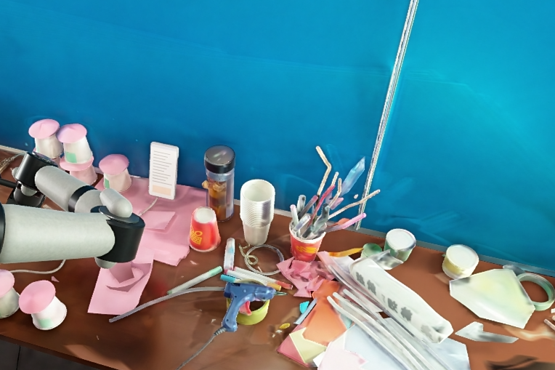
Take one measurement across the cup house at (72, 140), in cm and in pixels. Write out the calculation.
Physical span ≈ 9.7 cm
Edges: (68, 124), (78, 162)
Apparent span = √((78 − 68)² + (162 − 124)²) = 39 px
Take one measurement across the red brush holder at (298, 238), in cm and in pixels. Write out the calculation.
Physical span ≈ 23.5 cm
Edges: (291, 244), (364, 165)
Apparent span = √((364 − 291)² + (244 − 165)²) = 108 px
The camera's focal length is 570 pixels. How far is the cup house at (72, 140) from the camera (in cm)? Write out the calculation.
Distance = focal length × physical span / apparent span = 570 × 9.7 / 39 = 141.8 cm
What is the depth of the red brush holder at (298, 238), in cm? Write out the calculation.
Distance = focal length × physical span / apparent span = 570 × 23.5 / 108 = 124.0 cm
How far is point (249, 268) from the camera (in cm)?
128.7
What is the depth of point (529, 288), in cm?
126.0
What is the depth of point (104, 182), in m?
1.450
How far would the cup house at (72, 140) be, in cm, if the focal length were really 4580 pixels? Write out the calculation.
Distance = focal length × physical span / apparent span = 4580 × 9.7 / 39 = 1139.1 cm
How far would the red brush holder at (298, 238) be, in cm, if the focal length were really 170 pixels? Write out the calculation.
Distance = focal length × physical span / apparent span = 170 × 23.5 / 108 = 37.0 cm
